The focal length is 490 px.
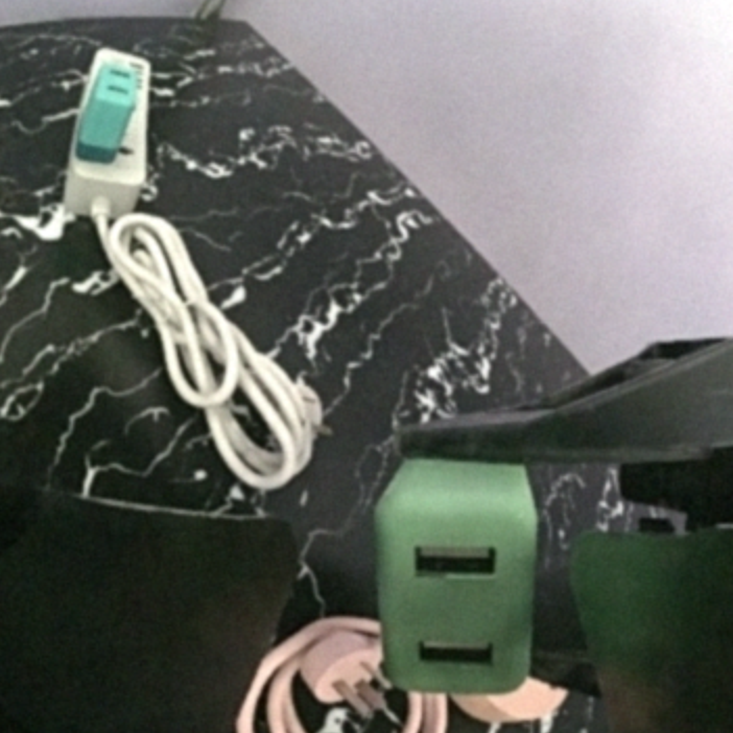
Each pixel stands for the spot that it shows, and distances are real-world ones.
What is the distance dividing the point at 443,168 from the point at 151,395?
45.1 cm

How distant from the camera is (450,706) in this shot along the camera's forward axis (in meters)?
0.231

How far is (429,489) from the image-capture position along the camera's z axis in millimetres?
74

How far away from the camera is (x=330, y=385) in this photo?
1.051 ft

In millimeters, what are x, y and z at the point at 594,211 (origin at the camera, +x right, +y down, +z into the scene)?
(259, -181, 501)

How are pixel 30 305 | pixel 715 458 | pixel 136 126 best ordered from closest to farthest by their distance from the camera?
1. pixel 715 458
2. pixel 30 305
3. pixel 136 126

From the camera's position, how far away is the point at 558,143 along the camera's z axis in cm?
47.7

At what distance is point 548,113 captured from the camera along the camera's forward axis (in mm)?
465

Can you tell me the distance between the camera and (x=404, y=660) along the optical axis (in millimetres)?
73

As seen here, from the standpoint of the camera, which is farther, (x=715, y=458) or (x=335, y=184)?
(x=335, y=184)

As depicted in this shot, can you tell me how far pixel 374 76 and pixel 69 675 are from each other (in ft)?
2.033

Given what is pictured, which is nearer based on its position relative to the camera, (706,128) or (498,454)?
(498,454)

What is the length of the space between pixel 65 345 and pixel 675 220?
0.583m

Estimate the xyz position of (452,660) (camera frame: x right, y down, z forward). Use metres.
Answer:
(0.012, 0.051, 0.073)

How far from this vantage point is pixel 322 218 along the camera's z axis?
41.2cm

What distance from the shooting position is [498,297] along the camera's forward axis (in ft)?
1.766

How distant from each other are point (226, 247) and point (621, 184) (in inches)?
16.83
